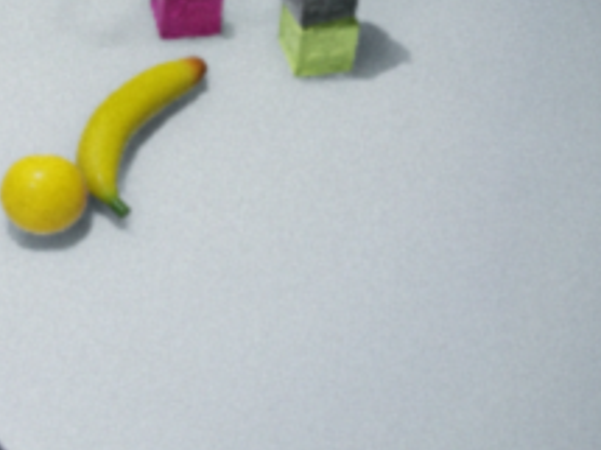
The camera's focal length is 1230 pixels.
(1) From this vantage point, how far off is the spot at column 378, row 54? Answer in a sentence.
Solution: I'd say 1.106 m.
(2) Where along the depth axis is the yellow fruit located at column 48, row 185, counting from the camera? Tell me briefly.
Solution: 0.893 m or so.
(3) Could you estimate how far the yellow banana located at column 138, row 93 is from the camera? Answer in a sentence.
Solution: I'd say 0.989 m.
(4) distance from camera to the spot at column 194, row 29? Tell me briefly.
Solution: 1.090 m or so.
